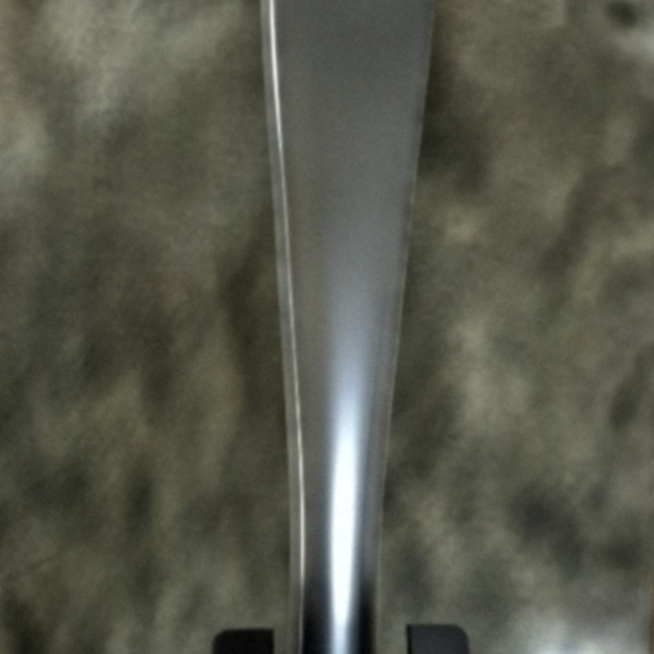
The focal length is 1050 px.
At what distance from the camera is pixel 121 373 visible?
0.158 meters

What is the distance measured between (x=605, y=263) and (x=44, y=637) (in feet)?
0.334

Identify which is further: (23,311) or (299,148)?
(23,311)

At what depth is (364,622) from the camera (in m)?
0.122

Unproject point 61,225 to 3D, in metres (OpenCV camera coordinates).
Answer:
(-0.040, -0.015, 0.156)

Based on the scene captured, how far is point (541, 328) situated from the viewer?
0.154 m

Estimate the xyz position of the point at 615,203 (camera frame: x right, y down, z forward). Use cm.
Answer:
(4.1, -1.8, 15.2)

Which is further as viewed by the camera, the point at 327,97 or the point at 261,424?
the point at 261,424

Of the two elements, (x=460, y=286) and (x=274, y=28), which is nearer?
(x=274, y=28)

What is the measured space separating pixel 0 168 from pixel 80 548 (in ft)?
0.194

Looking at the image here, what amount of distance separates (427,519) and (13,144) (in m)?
0.084

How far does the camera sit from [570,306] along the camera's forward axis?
0.154 metres

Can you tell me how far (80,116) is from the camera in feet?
0.507

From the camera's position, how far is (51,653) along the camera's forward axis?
0.163 meters

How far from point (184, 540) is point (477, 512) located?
0.044 metres

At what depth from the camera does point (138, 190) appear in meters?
0.155

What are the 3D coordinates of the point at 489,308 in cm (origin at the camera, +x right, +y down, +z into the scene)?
(2.4, -0.3, 15.4)

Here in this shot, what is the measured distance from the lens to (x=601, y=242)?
6.00 inches

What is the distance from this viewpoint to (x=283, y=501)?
0.521ft

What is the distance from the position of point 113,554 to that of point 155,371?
0.029 m

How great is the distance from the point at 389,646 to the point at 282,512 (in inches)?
1.00
